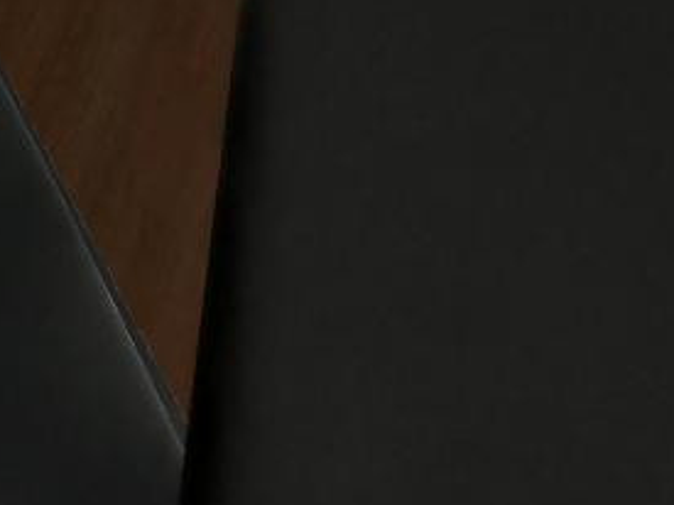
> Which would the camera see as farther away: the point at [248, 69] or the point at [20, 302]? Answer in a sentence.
The more distant is the point at [20, 302].
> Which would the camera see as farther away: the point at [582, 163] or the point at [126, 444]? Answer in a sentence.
The more distant is the point at [126, 444].
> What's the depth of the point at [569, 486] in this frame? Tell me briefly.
Close to 0.076m.
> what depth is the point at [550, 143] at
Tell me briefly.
Maybe 0.086m.
